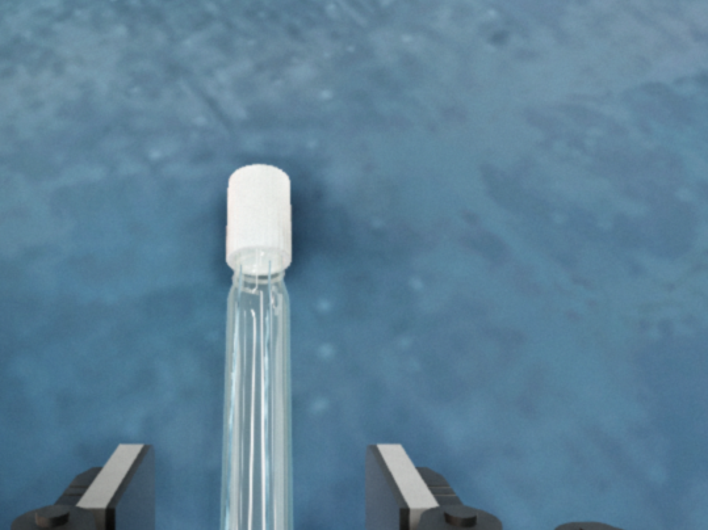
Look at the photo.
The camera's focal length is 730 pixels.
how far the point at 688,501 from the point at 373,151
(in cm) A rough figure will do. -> Roughly 13 cm.
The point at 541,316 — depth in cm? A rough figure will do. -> Roughly 22 cm.
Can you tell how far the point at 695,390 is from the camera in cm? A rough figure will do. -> Roughly 21 cm.
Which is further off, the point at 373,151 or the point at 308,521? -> The point at 373,151.
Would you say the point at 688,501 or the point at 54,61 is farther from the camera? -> The point at 54,61.
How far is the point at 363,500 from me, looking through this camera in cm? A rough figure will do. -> Roughly 19 cm.
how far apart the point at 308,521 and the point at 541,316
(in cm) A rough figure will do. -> Roughly 9 cm.
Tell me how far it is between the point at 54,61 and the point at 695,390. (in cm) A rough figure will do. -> Roughly 23 cm.
